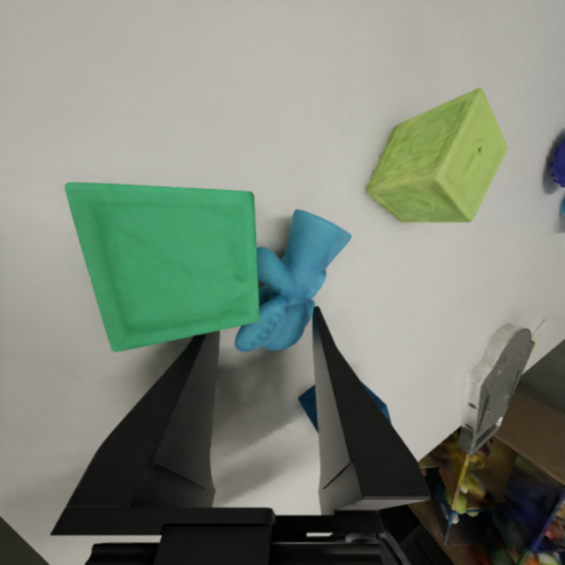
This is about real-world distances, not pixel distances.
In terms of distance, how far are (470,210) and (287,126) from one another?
0.430 ft

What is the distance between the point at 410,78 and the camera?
0.152m

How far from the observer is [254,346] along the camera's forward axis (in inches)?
4.13

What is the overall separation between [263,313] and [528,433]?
1.100m

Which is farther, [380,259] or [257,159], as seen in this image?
[380,259]

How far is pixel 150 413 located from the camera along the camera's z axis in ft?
0.248

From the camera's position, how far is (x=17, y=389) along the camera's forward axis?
10.3 cm

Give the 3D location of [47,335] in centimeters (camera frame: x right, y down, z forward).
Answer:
(-11.9, 2.7, 10.3)

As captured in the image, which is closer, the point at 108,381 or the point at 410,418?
the point at 108,381

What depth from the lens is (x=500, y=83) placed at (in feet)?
0.639

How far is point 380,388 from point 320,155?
0.257 meters

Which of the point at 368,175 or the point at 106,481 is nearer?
the point at 106,481

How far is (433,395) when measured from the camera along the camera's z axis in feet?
1.027

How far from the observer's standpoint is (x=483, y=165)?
13.0cm

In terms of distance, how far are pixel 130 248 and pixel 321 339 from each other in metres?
0.087

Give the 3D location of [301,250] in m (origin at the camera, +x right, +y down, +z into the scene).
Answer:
(0.009, -0.016, 0.101)

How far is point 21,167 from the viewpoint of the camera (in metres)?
0.085
